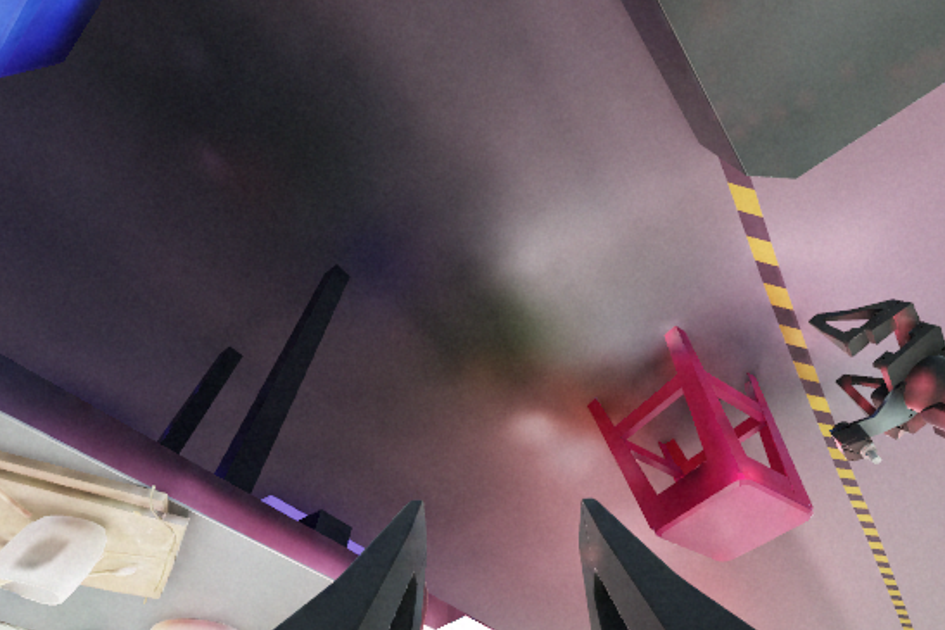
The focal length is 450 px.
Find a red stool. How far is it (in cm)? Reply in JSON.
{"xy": [709, 515], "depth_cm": 102.7}
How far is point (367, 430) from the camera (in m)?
1.520
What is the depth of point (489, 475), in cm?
167.3
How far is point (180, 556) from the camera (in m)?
0.343
